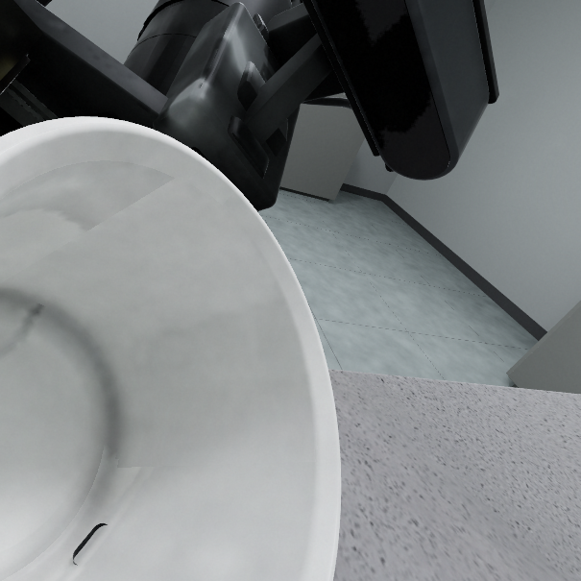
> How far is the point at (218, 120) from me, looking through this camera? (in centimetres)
9.9
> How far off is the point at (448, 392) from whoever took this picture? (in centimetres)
39.9
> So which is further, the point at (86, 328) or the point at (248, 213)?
point at (86, 328)
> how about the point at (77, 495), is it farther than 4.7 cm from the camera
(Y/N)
Y
